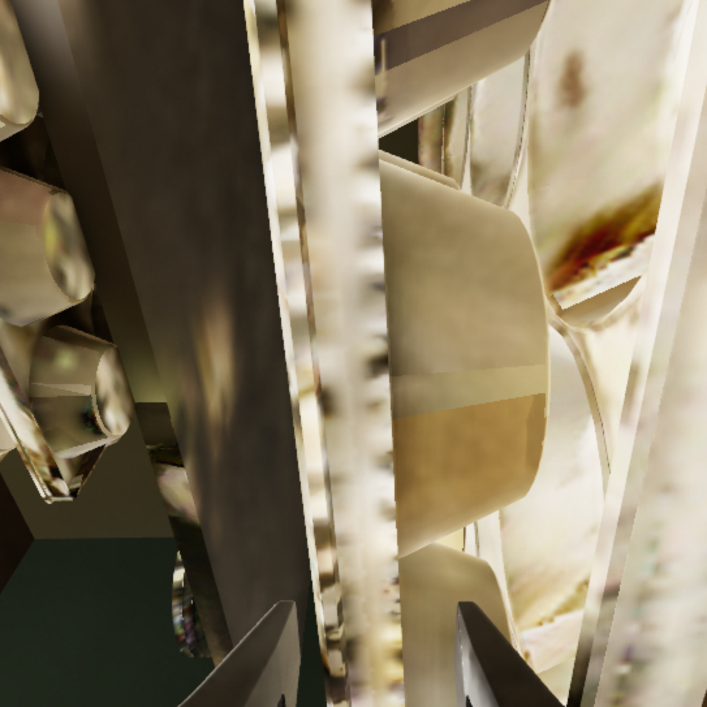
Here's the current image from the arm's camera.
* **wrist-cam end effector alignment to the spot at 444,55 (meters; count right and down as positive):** 0.01, -0.09
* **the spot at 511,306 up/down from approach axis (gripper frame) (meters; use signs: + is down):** -0.06
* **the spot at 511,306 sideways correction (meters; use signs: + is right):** 0.02
